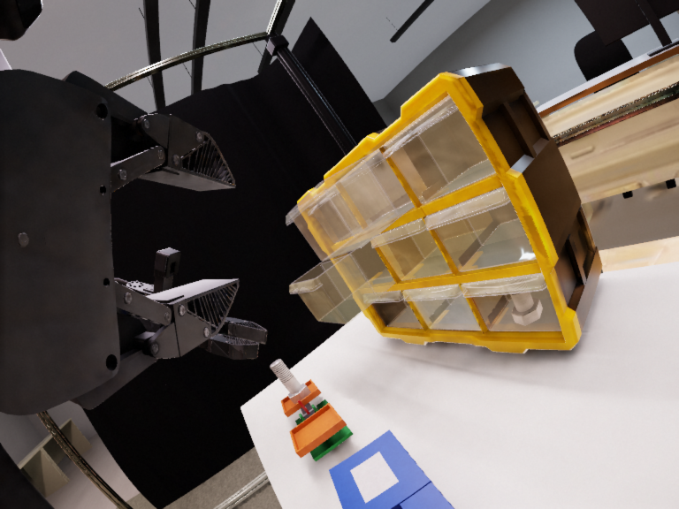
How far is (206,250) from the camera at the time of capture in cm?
164.3

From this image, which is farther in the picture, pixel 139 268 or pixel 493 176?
pixel 139 268

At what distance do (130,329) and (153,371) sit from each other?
68.09 inches

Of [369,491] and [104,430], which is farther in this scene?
[104,430]

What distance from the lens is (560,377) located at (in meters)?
0.252

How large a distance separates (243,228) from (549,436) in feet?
5.721

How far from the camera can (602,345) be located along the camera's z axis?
9.48 inches

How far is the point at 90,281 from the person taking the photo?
6.0 cm

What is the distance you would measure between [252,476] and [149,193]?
165.0 cm

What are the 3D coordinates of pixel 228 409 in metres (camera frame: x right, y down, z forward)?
(-0.634, 0.887, 1.559)

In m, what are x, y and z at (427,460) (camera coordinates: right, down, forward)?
(0.092, 0.216, 0.269)

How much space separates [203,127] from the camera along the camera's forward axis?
171.2cm

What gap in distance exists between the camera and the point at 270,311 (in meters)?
1.734

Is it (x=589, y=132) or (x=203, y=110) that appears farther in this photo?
(x=203, y=110)

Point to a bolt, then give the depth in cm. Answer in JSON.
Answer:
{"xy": [284, 377], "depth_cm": 48.6}

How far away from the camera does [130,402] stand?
1326 mm

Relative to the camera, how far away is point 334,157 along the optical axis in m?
2.030

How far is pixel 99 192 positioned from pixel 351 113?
2.035 meters

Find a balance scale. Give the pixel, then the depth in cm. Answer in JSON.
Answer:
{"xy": [316, 429], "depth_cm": 36.0}
